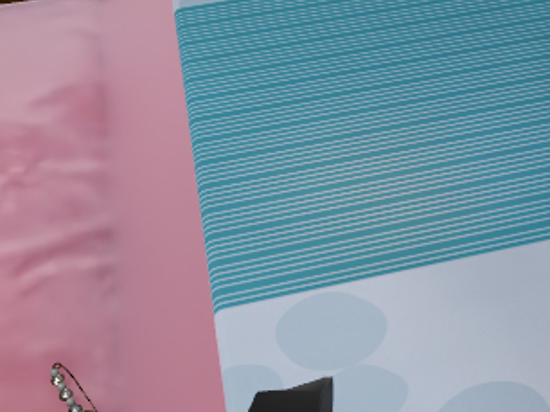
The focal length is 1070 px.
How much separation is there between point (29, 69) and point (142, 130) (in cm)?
11.6

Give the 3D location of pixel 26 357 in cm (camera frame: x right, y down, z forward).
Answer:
(-14.0, 8.5, 62.9)

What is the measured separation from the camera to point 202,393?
60.0 cm

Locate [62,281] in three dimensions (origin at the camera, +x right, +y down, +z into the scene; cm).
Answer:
(-12.8, 4.5, 66.6)

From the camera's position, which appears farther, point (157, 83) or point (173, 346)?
point (157, 83)

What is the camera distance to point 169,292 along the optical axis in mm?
653

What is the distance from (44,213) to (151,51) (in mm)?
170

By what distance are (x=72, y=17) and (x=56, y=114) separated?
11.7 cm

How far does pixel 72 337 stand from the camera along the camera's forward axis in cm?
63.6

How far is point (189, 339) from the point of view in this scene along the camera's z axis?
627mm

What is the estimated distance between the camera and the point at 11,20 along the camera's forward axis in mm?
857

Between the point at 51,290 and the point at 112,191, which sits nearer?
the point at 51,290

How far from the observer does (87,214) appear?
70.2 cm

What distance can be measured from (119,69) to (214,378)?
0.943 feet

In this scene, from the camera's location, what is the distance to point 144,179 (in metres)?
0.720

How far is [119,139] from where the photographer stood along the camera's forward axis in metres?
0.748

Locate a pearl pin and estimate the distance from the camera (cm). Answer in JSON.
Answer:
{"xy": [63, 391], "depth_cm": 60.1}

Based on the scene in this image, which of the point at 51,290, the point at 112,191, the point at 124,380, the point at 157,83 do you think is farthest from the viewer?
the point at 157,83
